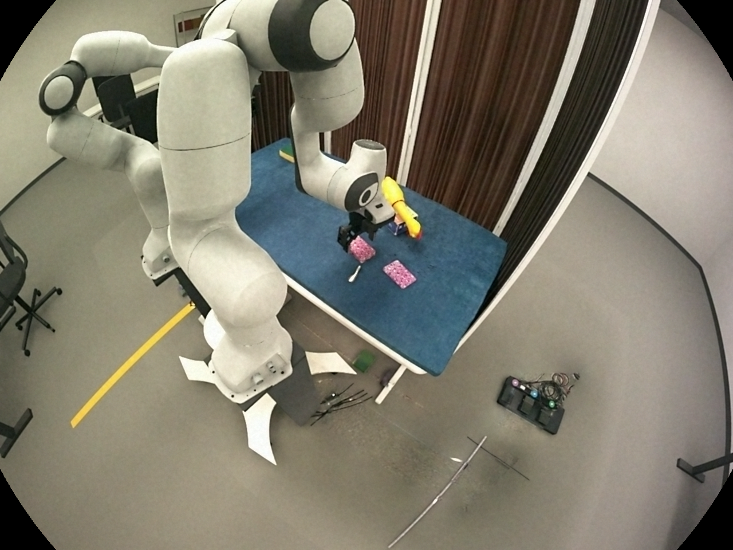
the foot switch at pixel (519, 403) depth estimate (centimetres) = 127
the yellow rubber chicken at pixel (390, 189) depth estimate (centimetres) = 93
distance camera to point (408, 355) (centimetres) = 69
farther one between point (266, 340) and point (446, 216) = point (446, 216)
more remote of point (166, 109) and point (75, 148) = point (75, 148)
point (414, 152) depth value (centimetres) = 118
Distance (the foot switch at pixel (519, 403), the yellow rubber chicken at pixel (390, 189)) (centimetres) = 126
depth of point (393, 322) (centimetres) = 74
